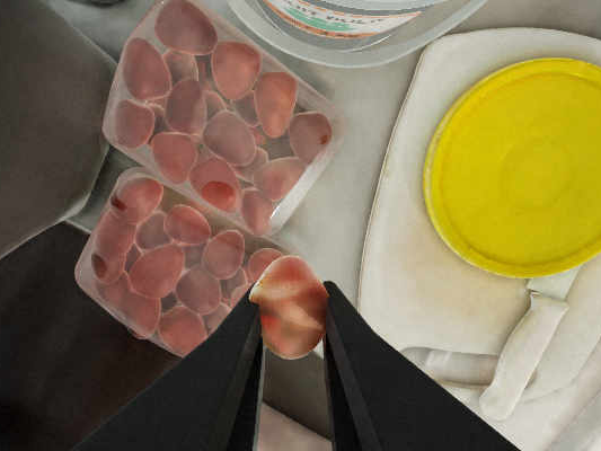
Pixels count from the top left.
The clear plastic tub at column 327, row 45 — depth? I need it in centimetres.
Looks like 26.4 cm.

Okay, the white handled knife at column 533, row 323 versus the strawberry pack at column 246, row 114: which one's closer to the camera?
The strawberry pack.

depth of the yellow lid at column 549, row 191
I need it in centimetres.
I'd estimate 29.8 cm.

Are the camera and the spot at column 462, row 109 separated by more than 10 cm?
Yes.

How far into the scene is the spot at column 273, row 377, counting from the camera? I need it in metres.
The depth is 0.356 m.

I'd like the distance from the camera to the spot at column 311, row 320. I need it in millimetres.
99 mm from the camera.

